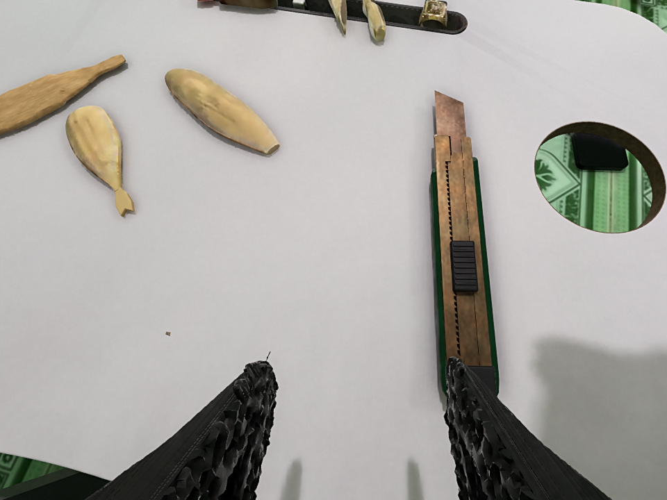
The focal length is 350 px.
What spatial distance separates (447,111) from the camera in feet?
0.697

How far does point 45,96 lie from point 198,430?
28.2cm

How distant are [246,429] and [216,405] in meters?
0.012

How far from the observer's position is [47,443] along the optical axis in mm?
188

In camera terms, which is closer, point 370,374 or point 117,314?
point 370,374

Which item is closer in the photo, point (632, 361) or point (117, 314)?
point (632, 361)

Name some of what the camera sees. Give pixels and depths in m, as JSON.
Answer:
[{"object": "carved pale wooden fish", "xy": [89, 149], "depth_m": 0.234}, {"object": "utility knife", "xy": [457, 282], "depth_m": 0.172}]

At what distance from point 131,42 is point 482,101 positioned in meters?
0.259

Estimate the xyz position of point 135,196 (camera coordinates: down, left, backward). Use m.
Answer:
(-0.033, 0.121, -0.230)

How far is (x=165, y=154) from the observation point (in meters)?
0.238

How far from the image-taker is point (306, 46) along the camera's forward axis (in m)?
0.256

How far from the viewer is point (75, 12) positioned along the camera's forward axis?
11.49 inches

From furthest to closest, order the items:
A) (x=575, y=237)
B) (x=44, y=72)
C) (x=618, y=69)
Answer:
(x=44, y=72)
(x=618, y=69)
(x=575, y=237)

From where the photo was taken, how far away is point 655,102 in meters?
0.208

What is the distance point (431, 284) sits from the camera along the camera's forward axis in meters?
0.188

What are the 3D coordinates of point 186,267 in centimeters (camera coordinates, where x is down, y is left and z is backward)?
(1.0, 8.3, -21.0)

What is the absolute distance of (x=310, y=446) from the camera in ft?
0.560

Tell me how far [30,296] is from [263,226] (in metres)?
0.135
